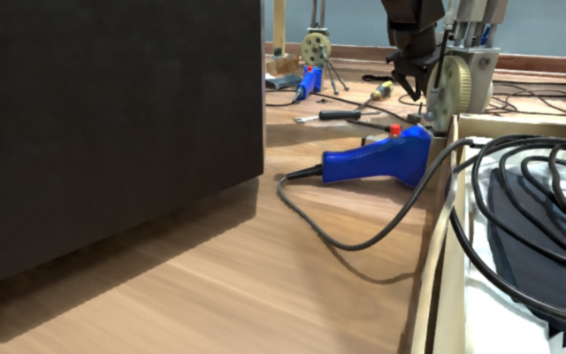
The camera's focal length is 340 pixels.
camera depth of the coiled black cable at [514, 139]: 25.3 centimeters
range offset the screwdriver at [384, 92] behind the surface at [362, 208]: 44.9 centimeters
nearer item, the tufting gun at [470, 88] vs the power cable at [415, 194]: the power cable
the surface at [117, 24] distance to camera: 19.8 centimeters
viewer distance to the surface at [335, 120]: 65.3 centimeters
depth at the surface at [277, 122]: 64.0 centimeters
